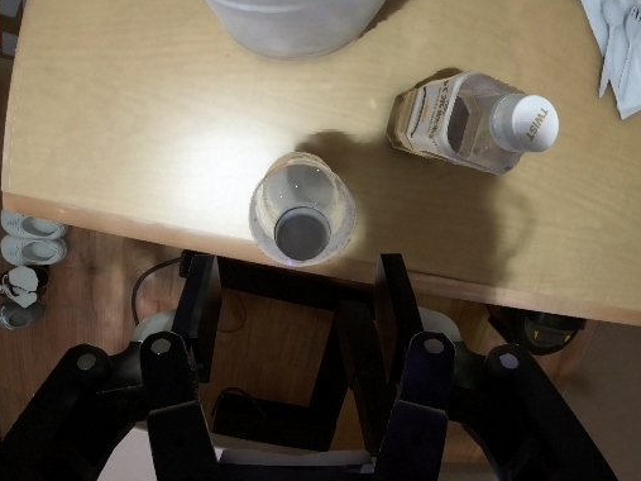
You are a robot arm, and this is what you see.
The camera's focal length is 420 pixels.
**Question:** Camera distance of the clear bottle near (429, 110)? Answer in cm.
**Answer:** 28.0 cm

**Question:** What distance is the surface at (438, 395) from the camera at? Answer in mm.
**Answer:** 86 mm

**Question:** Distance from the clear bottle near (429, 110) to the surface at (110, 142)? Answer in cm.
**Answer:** 30.7 cm

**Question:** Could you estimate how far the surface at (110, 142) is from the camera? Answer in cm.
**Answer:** 38.2 cm

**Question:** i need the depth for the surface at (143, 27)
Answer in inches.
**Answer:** 13.9 in

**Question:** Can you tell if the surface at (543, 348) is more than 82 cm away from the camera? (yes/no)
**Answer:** Yes

